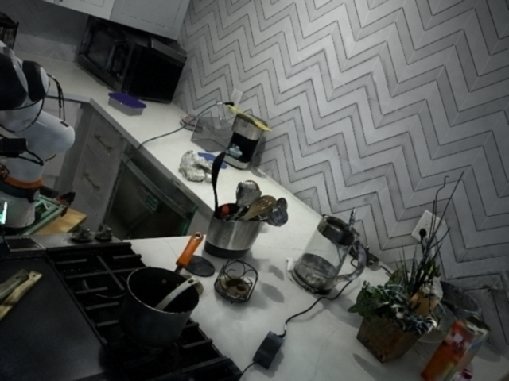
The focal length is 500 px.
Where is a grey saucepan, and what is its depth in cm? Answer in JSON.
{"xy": [176, 313], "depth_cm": 107.9}
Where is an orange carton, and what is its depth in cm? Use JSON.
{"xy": [472, 331], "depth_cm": 141.2}
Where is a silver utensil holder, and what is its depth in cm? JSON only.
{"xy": [231, 242], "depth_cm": 164.5}
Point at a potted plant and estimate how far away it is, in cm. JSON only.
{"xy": [382, 317], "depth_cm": 147.1}
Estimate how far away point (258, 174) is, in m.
2.638
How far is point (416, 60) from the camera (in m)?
2.092
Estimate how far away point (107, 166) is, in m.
2.585
